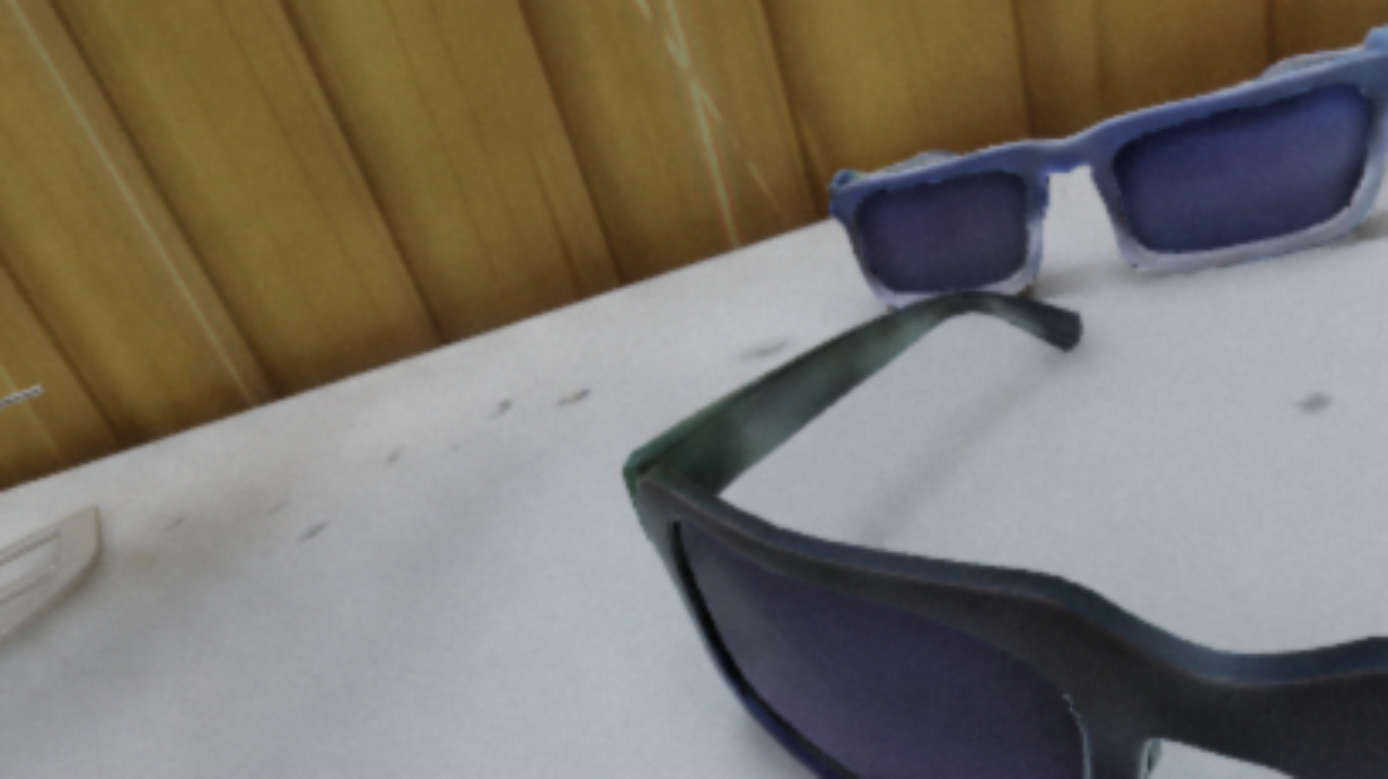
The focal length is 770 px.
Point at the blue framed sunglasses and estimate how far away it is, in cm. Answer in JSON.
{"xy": [908, 225], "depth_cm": 24.5}
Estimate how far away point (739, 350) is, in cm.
27.2
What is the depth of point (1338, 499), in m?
0.118
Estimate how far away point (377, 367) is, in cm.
47.2
